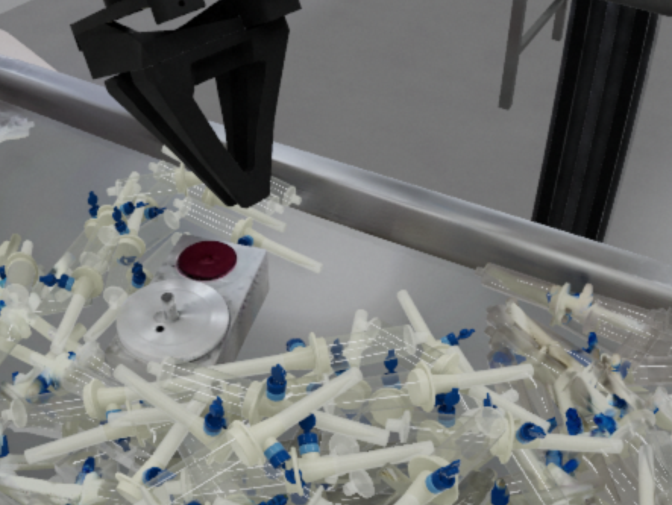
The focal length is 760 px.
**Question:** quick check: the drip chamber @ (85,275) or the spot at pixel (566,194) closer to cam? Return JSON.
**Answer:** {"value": "drip chamber @ (85,275)"}

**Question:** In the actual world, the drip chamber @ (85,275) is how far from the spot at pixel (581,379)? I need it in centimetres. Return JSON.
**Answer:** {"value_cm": 24.7}

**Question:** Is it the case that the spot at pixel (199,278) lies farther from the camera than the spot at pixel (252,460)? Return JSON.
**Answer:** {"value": true}

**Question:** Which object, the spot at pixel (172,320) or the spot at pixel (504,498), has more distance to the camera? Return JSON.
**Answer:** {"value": "spot at pixel (172,320)"}

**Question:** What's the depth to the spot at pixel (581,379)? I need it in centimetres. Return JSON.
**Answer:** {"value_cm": 33.8}

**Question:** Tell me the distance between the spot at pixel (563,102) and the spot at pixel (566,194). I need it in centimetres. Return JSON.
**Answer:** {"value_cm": 13.7}

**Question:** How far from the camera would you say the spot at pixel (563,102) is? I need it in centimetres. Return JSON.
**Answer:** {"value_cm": 85.1}

